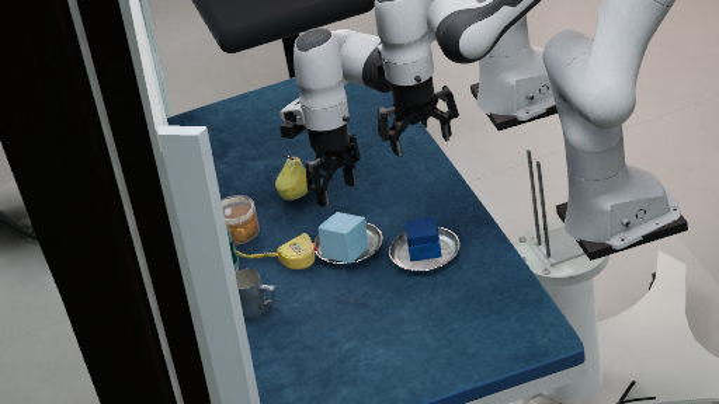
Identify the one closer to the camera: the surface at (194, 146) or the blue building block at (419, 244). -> The surface at (194, 146).
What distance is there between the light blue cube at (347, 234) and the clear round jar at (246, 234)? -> 0.25 m.
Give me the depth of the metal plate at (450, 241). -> 3.60 m.
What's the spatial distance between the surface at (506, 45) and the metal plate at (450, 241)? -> 0.48 m.
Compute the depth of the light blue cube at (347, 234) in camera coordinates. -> 3.54 m.
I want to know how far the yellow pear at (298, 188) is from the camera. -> 3.76 m.
